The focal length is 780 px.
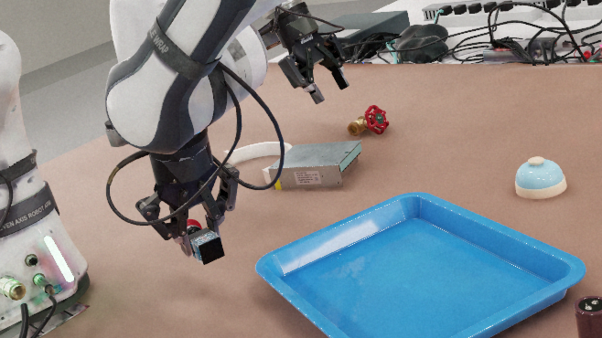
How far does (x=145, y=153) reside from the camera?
89.7 centimetres

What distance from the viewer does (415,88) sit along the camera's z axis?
1.63m

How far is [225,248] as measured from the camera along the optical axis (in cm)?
113.3

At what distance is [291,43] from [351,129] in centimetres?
19.6

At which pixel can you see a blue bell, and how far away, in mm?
(535, 171), 1041 mm

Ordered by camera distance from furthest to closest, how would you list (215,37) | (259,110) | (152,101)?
(259,110), (152,101), (215,37)

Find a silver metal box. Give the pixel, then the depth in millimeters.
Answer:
(323, 157), 1271 millimeters

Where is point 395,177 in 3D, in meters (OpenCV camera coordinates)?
(0.147, 0.013, 1.224)

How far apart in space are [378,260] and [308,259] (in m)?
0.09

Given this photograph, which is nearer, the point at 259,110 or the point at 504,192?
the point at 504,192

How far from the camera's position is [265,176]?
132.6 cm

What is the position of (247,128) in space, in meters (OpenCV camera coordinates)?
(-0.115, -0.087, 1.664)

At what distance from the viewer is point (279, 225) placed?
1165 millimetres

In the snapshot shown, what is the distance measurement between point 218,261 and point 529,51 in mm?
856

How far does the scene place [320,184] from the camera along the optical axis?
125.4 centimetres

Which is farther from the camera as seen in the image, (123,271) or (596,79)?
(596,79)

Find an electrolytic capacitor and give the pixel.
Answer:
(598, 318)

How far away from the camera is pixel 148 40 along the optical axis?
0.67 m

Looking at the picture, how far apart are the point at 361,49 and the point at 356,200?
2.746ft

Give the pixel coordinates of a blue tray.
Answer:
[456,279]

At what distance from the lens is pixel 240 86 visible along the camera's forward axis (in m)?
0.77

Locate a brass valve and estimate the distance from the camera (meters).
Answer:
(352,128), 1.455 meters
